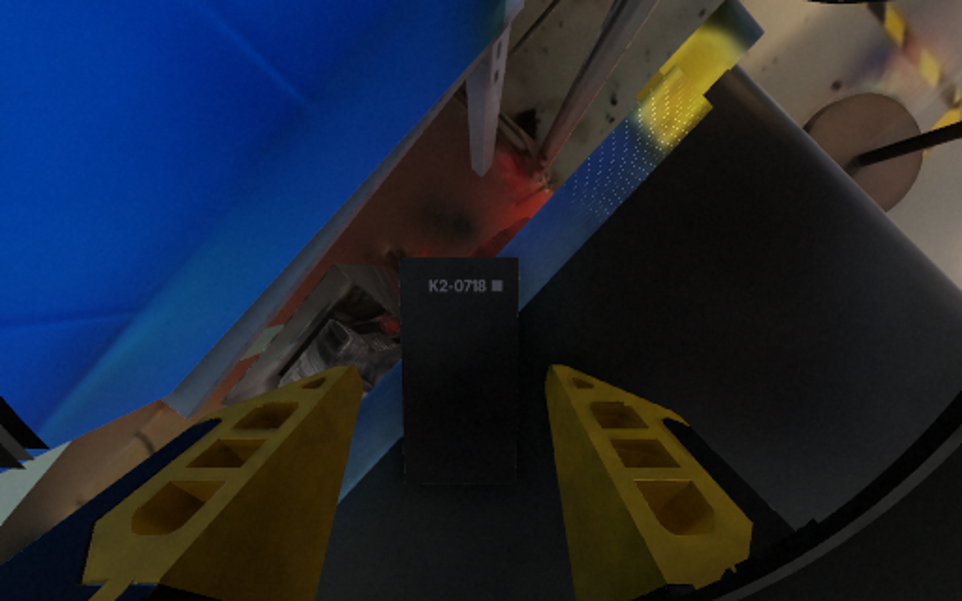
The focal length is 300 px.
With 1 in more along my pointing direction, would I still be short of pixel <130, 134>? yes
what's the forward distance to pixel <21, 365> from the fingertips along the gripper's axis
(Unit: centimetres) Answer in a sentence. Counting only the direction the gripper points, pixel <21, 365> is ahead of the jaw tips by 4.1 cm.
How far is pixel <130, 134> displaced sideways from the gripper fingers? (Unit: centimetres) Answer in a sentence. The left/right displacement of pixel <130, 134> relative to the tool tip is 13.7 cm left.
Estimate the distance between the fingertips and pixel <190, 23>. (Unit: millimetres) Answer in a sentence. Measured at the fingertips, my distance to pixel <190, 23> is 166 mm.
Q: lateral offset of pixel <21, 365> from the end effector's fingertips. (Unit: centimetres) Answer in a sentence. Measured left/right from the fingertips, pixel <21, 365> sits 24.3 cm left.
